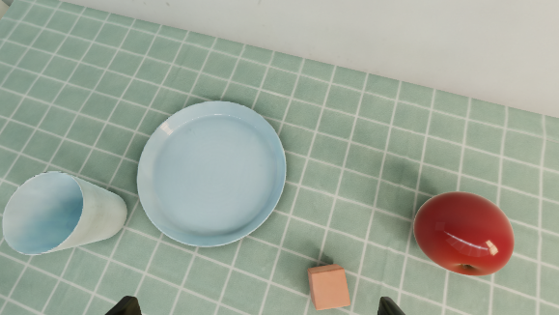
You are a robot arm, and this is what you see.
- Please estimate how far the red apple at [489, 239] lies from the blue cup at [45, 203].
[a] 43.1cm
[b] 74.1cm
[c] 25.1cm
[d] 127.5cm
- [a]
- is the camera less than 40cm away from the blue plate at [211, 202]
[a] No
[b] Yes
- [b]
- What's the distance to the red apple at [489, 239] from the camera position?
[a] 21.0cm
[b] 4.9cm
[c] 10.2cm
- [a]
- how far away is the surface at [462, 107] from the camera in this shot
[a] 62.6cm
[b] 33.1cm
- [b]
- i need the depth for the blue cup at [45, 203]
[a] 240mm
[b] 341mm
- [a]
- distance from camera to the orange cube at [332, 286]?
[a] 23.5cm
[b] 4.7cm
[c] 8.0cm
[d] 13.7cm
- [a]
